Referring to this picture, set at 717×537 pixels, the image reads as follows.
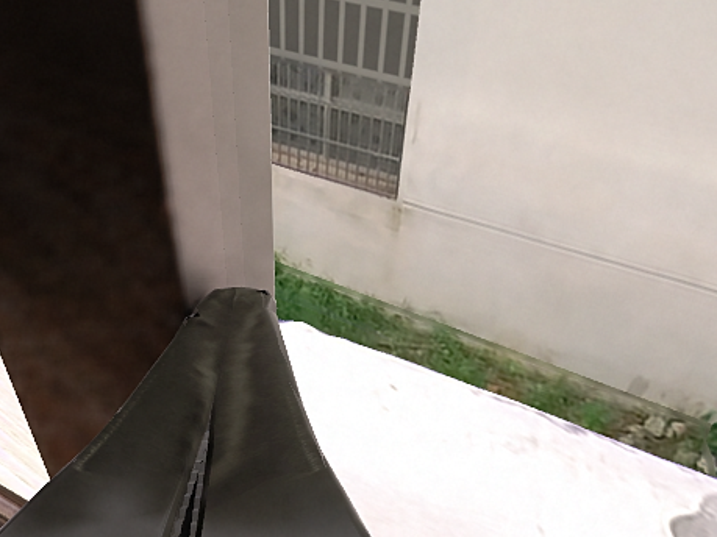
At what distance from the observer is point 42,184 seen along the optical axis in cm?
7.4

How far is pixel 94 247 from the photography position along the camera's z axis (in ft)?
0.252

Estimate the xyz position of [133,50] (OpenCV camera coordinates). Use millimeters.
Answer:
(-20, -19, 57)

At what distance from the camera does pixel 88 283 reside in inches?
3.22

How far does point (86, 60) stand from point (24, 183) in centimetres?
2.3

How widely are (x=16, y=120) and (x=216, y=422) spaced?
41 millimetres

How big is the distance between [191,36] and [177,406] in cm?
3.4

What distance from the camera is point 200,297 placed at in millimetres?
79

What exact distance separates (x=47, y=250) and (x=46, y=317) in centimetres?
1.4

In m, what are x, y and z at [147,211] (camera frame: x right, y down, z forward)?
(-0.022, -0.006, 0.069)

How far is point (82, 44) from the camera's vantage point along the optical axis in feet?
0.195

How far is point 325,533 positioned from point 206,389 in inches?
0.79

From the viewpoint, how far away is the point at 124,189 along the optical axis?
0.225ft

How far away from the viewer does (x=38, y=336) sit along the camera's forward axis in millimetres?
96

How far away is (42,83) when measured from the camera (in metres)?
0.064

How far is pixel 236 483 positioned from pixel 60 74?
4.3cm

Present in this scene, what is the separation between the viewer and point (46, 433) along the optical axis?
4.55 inches

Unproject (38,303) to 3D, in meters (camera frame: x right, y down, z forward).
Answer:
(-0.044, 0.005, 0.090)
